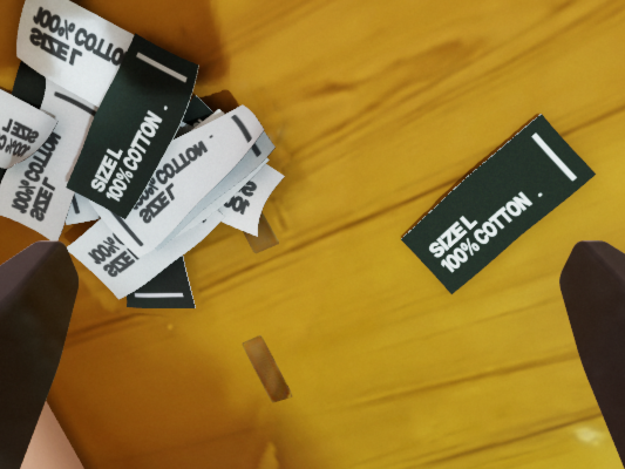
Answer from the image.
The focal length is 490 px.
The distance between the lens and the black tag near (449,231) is 25.6 centimetres.
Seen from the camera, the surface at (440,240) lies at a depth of 25.8 centimetres.
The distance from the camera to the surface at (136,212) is 26.0 centimetres.
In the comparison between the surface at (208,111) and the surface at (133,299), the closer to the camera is the surface at (208,111).
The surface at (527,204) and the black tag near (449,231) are 4.0 centimetres apart.
